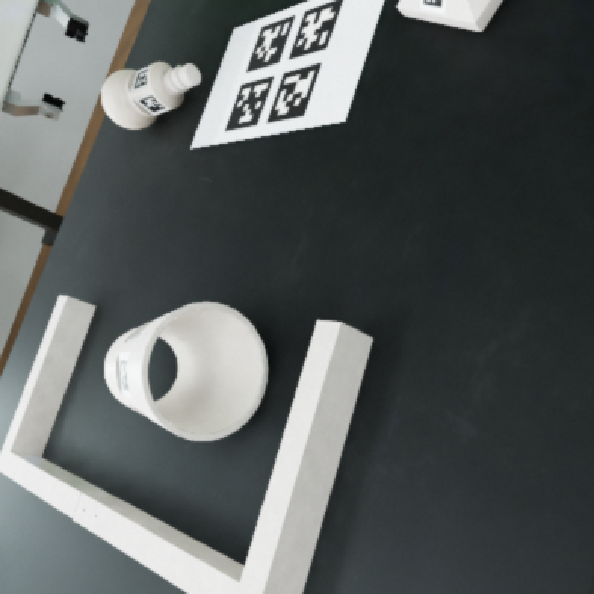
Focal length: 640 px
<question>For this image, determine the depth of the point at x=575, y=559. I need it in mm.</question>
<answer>roughly 251 millimetres</answer>
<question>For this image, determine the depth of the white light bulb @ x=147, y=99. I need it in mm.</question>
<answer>roughly 662 millimetres</answer>
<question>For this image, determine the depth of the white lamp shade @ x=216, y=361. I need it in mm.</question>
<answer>roughly 466 millimetres</answer>
